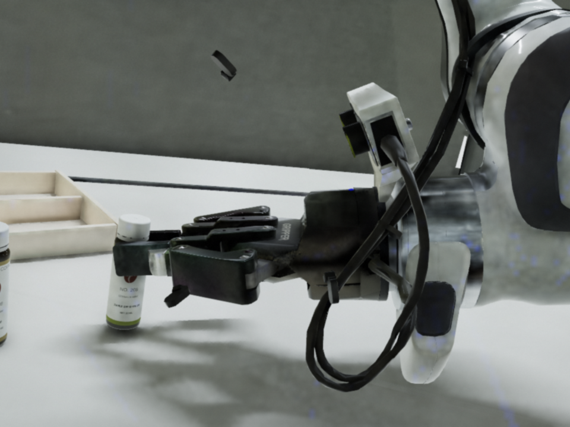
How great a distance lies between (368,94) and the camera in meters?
0.36

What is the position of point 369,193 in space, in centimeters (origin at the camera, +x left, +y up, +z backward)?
(-5.4, 1.3, -38.3)

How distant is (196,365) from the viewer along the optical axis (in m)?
0.39

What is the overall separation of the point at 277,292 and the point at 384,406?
166 mm

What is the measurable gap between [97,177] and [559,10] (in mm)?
579

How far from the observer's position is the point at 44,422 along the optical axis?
0.32 m

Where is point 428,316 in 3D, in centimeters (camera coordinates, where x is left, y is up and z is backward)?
(-8.0, -5.8, -33.8)

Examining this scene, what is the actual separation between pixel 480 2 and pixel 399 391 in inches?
10.57

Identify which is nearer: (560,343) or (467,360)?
(467,360)

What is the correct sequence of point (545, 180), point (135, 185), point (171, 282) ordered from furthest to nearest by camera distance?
point (135, 185), point (171, 282), point (545, 180)

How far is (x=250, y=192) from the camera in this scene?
849 millimetres

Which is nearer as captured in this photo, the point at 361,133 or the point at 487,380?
the point at 361,133

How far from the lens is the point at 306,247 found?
0.36m

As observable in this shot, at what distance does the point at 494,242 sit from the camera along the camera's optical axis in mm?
352

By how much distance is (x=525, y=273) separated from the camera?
0.36 meters

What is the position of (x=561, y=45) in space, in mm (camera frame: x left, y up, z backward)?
(-141, 86, -311)

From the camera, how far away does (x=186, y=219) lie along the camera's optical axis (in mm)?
673

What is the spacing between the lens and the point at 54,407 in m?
0.33

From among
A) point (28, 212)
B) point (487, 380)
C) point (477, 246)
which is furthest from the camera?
point (28, 212)

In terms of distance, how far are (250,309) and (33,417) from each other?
20.2 centimetres

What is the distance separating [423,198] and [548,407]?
18.5 centimetres

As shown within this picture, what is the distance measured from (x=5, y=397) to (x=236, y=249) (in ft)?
0.51
